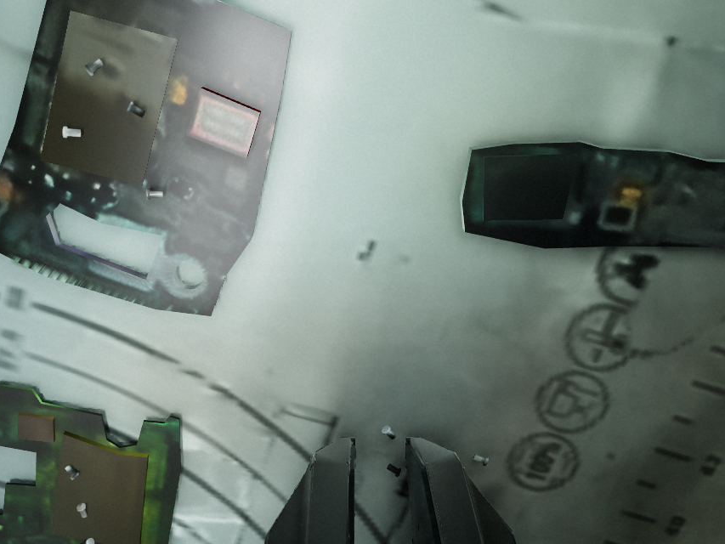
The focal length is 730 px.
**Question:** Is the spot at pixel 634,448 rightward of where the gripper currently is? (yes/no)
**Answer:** yes

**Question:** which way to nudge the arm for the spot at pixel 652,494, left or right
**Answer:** right

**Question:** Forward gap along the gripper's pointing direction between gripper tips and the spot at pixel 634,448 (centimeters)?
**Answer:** 0.7 cm

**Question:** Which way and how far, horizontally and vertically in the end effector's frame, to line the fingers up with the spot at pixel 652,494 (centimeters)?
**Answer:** right by 7.1 cm; down by 1.9 cm

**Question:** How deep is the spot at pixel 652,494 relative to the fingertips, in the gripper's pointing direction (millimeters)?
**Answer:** 7 mm

